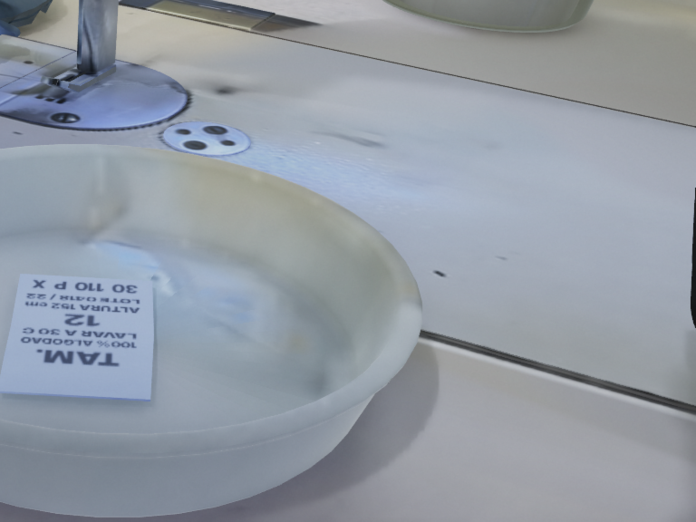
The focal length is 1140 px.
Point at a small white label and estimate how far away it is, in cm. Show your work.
Location: (79, 318)
Endpoints: (9, 333), (153, 341)
Apparent size = sqrt((153 - 9)^2 + (341 - 333)^2) = 144 px
Real size ≈ 2.6 cm
Depth = focal length * real size / apparent size = 1140 * 2.6 / 144 = 20.6 cm
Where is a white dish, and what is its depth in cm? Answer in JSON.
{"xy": [298, 287], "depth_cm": 23.7}
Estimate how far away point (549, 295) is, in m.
0.253
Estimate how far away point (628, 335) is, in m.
0.240
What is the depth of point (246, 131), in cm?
32.4
